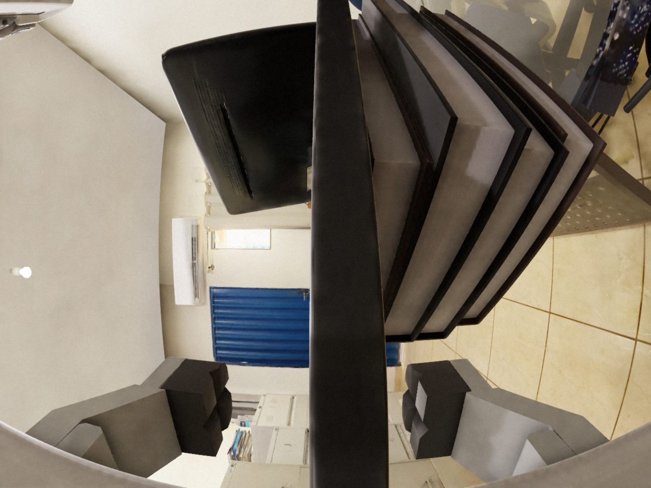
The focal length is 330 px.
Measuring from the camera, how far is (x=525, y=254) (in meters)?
0.216

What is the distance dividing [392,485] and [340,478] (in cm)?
150.2

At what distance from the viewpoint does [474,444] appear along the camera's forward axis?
53mm

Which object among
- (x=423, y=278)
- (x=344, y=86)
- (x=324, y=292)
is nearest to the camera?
(x=324, y=292)

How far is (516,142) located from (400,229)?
0.241ft

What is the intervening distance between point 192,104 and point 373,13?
1.171 feet

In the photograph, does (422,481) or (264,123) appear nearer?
(264,123)

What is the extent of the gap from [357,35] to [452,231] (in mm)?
216

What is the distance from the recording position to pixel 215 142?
1.854 ft

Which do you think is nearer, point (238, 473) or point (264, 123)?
point (264, 123)

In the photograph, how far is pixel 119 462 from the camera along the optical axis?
4.5cm

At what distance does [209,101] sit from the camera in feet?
1.568

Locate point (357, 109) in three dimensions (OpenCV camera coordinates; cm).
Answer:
(1.3, -5.4, 12.4)

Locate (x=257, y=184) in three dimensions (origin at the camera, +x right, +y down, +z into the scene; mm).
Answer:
(-147, -128, 699)

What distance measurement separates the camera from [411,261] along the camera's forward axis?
187 mm

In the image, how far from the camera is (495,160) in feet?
0.421

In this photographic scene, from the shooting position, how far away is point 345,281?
0.304 ft
